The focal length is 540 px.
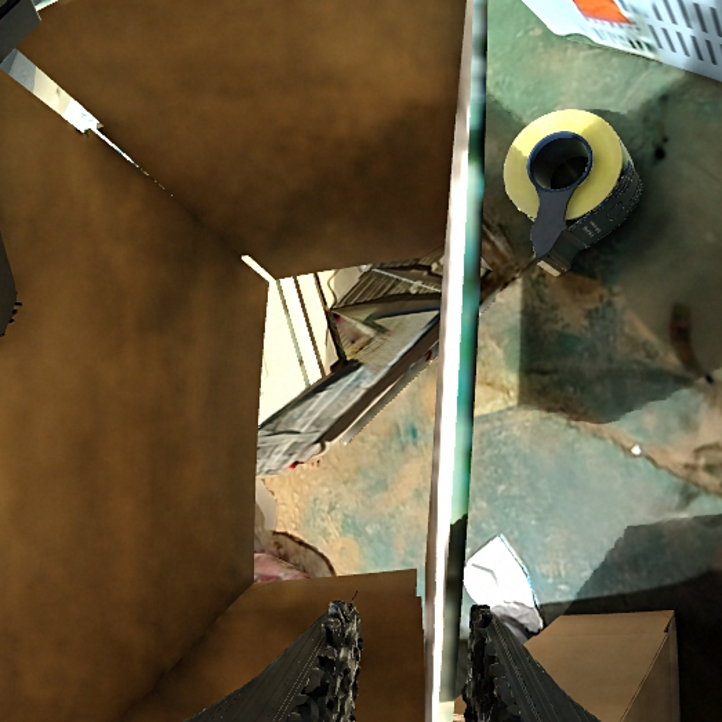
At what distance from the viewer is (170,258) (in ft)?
0.875

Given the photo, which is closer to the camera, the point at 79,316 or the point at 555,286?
the point at 79,316

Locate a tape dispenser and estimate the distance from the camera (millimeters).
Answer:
(565, 236), 540 millimeters

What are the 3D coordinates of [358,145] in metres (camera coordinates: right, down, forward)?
(-0.003, -0.101, 0.241)

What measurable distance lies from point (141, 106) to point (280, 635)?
284 mm

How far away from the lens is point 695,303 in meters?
0.486

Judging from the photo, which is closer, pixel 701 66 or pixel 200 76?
pixel 200 76

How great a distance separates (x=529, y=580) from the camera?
1.900 ft

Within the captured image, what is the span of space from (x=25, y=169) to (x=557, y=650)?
0.534m

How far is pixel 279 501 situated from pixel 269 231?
0.637 meters

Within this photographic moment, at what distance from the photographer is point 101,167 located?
0.197m

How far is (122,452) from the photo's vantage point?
22.5cm

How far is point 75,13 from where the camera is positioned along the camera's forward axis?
124 millimetres

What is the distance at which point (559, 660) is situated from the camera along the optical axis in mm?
411

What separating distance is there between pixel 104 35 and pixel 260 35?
0.165 ft

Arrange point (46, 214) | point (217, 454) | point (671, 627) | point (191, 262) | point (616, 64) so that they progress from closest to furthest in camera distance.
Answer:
point (46, 214)
point (191, 262)
point (217, 454)
point (671, 627)
point (616, 64)

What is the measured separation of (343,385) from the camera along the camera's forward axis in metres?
0.606

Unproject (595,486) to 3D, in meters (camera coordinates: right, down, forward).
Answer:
(0.256, 0.134, 0.540)
